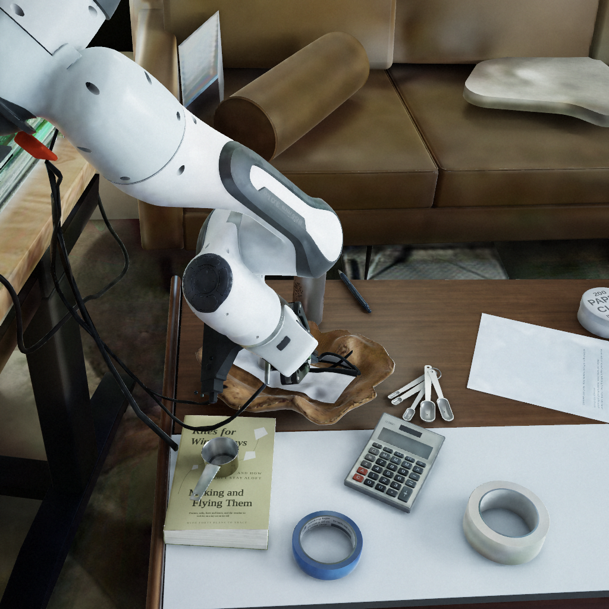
| nearer to lens (the spot at [402, 369] / the grey calculator at [398, 458]) | The grey calculator at [398, 458]. |
| the cream masking tape at [487, 548] camera range | 107.3 centimetres. |
| depth reading for the white paper sheet at [508, 356] | 141.6 centimetres. |
| nearest to cam (the silver measuring scoop at [223, 464]|the bolster cushion at [339, 71]) | The silver measuring scoop. |
| the spot at [200, 455] compared to the spot at [460, 327], nearer | The spot at [200, 455]. |
| more remote of the spot at [194, 380] and the spot at [286, 564] | The spot at [194, 380]. |
